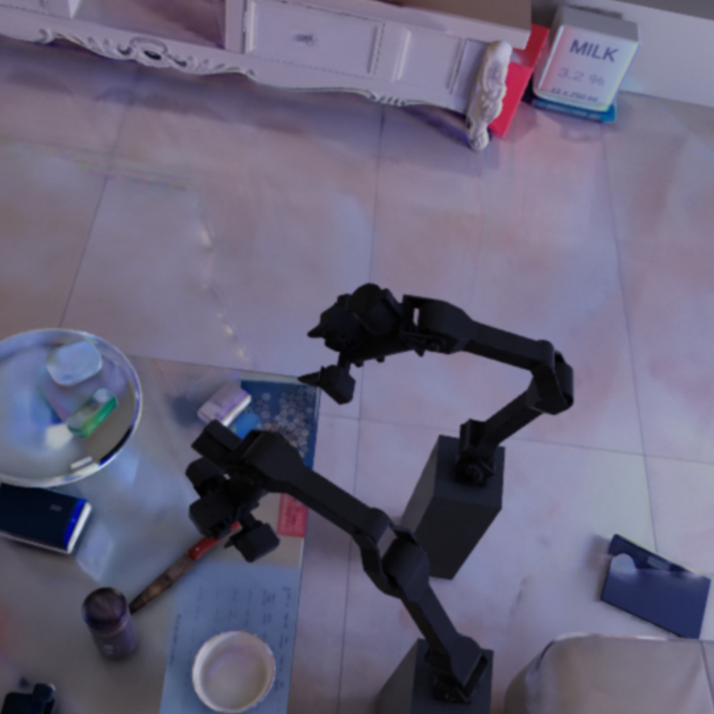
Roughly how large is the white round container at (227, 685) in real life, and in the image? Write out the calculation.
Real size ≈ 12.6 cm
Opposite edges: (233, 630), (233, 712)
Apparent size = 712 − 630 = 82 px
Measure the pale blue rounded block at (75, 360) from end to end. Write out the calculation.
Real size ≈ 8.7 cm
Opposite edges: (50, 372), (97, 351)
Apparent size = √((97 − 50)² + (372 − 351)²) = 51 px
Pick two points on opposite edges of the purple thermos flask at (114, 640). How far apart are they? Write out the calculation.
Real size ≈ 6.4 cm
Opposite edges: (96, 647), (135, 632)
Apparent size = √((135 − 96)² + (647 − 632)²) = 42 px
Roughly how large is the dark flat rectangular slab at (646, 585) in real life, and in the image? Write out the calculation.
Real size ≈ 26.1 cm
Opposite edges: (608, 568), (704, 612)
Apparent size = √((704 − 608)² + (612 − 568)²) = 106 px
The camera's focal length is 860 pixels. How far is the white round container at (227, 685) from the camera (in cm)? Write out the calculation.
Depth = focal length × real size / apparent size = 860 × 12.6 / 82 = 132.1 cm
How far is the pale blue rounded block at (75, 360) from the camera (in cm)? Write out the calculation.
Depth = focal length × real size / apparent size = 860 × 8.7 / 51 = 146.7 cm
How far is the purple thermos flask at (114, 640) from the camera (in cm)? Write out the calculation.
Depth = focal length × real size / apparent size = 860 × 6.4 / 42 = 131.0 cm
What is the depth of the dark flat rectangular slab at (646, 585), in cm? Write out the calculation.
Depth = focal length × real size / apparent size = 860 × 26.1 / 106 = 211.8 cm
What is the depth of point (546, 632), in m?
2.06
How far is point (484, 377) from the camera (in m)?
2.41
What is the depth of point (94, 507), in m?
1.52
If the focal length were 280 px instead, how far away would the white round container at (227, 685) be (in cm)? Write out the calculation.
Depth = focal length × real size / apparent size = 280 × 12.6 / 82 = 43.0 cm
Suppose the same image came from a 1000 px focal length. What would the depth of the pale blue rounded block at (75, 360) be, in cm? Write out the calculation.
Depth = focal length × real size / apparent size = 1000 × 8.7 / 51 = 170.6 cm
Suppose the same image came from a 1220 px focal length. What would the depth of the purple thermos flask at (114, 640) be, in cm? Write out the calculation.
Depth = focal length × real size / apparent size = 1220 × 6.4 / 42 = 185.9 cm
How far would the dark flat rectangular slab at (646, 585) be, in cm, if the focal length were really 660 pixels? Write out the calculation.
Depth = focal length × real size / apparent size = 660 × 26.1 / 106 = 162.5 cm
